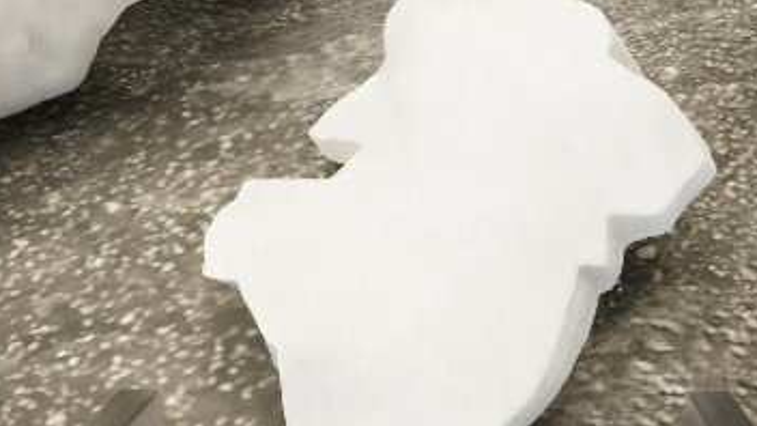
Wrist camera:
the white crumpled paper at pixel (452, 153) physical width (cm): 10
the white crumpled paper at pixel (452, 153) observed depth (cm): 23
